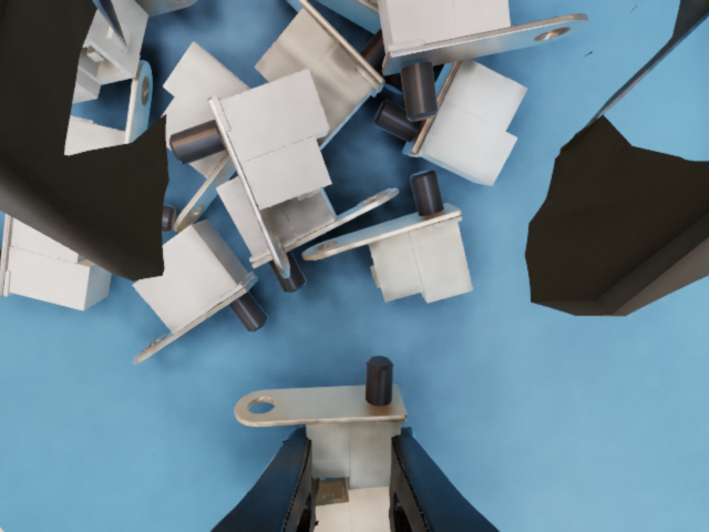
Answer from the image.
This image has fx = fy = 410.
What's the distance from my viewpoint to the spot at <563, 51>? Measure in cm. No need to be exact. 10 centimeters
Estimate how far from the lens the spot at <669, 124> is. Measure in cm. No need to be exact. 10 centimeters
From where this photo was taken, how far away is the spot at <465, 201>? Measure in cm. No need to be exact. 11 centimeters
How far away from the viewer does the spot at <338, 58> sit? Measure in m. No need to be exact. 0.09 meters
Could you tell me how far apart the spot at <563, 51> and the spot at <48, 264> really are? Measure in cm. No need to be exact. 13 centimeters
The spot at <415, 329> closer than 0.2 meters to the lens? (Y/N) Y
